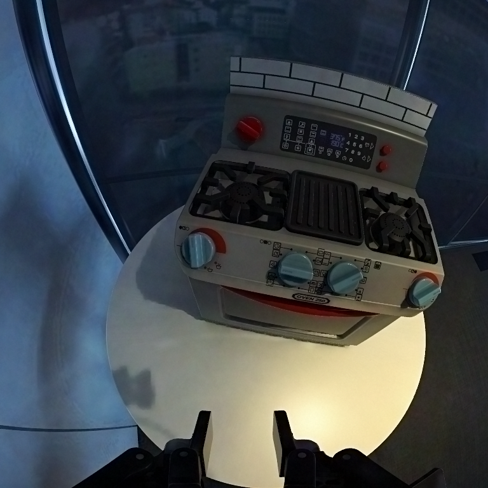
fingertips to the surface at (222, 399)	44.2 cm.
the grey toy stove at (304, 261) fingertip range	19.4 cm.
horizontal and vertical end effector correction for the surface at (285, 68)	Right 6.4 cm and up 38.4 cm.
